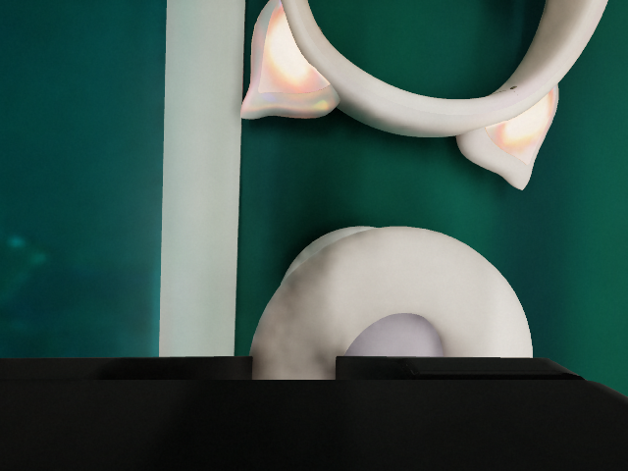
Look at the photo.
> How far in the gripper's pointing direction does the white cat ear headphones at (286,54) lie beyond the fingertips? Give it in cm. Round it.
4
